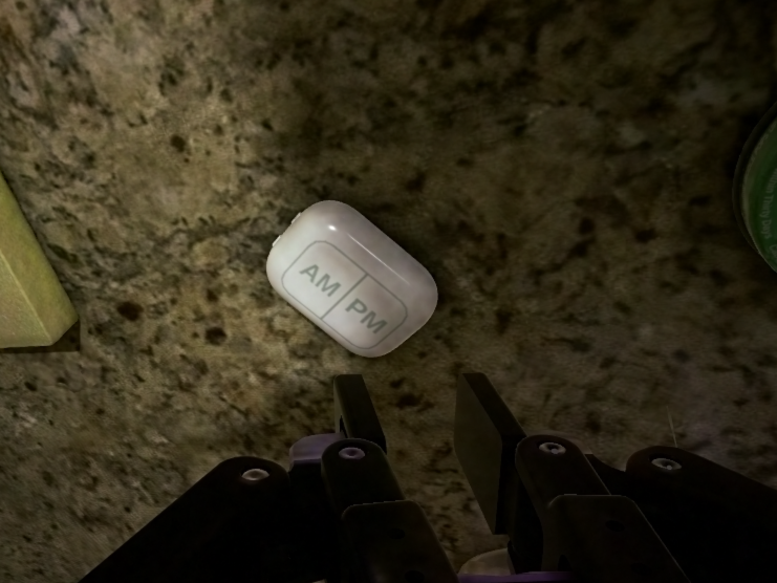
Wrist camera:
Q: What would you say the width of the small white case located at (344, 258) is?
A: 5.8 cm
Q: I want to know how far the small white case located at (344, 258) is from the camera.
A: 22.9 cm
